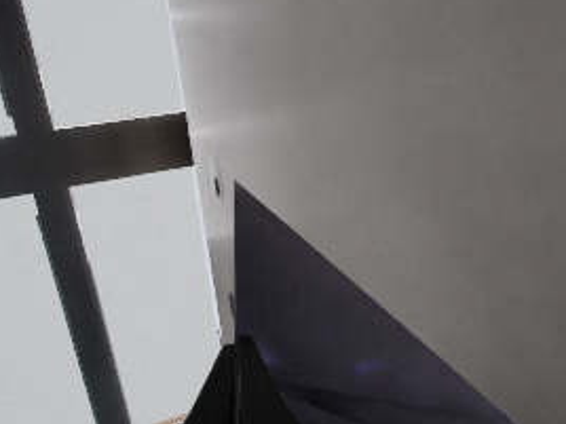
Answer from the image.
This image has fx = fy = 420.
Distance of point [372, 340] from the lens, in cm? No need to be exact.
Roughly 12 cm from the viewpoint.

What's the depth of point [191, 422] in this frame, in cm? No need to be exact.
I'd estimate 7 cm.

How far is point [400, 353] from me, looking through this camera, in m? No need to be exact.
The camera is 0.13 m from point [400, 353].

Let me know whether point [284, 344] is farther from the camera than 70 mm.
yes

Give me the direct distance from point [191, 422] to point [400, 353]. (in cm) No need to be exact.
I'd say 7 cm.

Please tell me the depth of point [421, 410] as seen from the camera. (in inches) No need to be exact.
Somewhere near 5 in.

